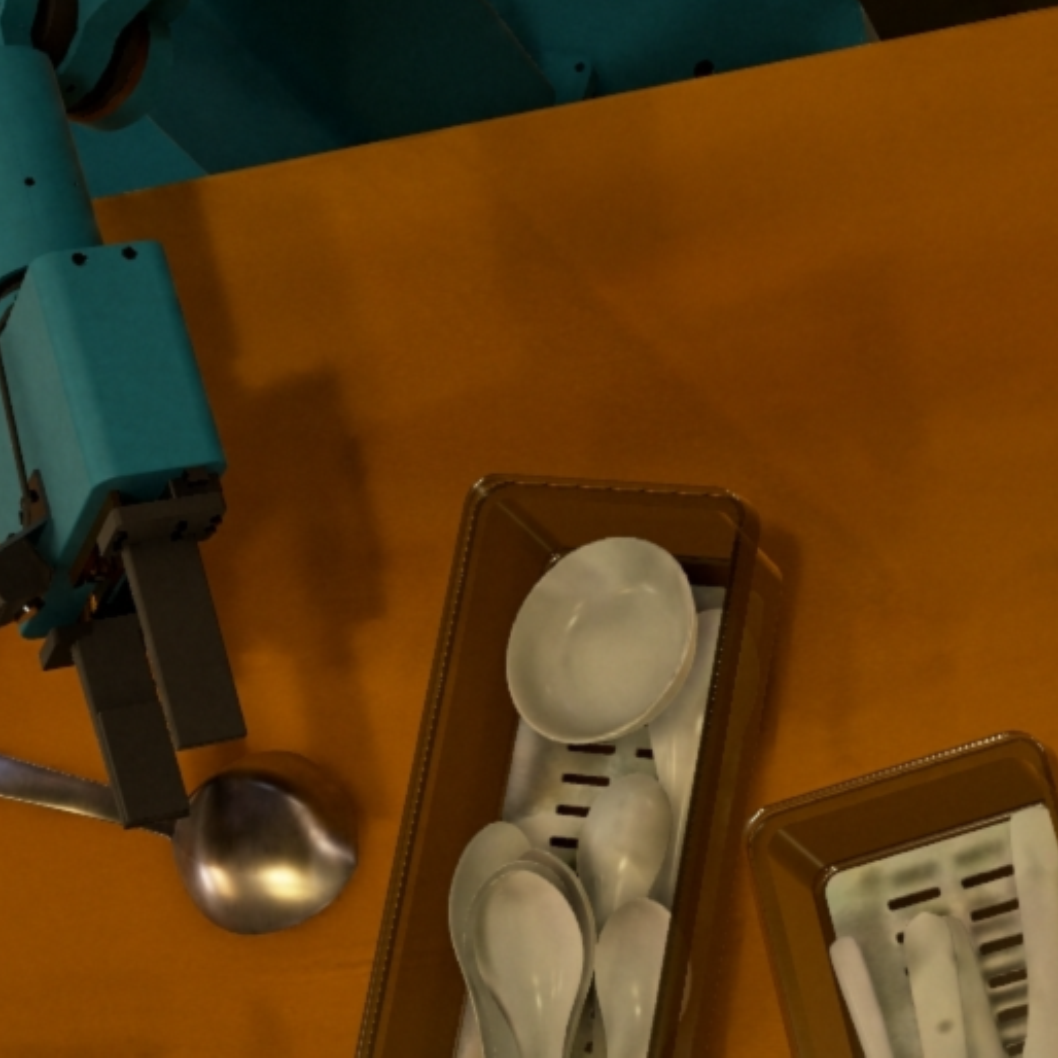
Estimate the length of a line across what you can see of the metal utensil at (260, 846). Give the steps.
True size ≈ 7.0 cm
Edges: (189, 897), (341, 790)
Size in pixels = √((341 − 189)² + (897 − 790)²) = 186 px
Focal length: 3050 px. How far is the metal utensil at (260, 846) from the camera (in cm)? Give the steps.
Distance from the camera = focal length × true size / size in pixels = 3050 × 7.0 / 186 = 114.8 cm
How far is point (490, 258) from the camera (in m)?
1.21
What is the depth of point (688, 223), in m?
1.18
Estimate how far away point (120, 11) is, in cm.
113.5
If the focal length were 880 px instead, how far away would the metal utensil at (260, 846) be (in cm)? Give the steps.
Distance from the camera = focal length × true size / size in pixels = 880 × 7.0 / 186 = 33.1 cm
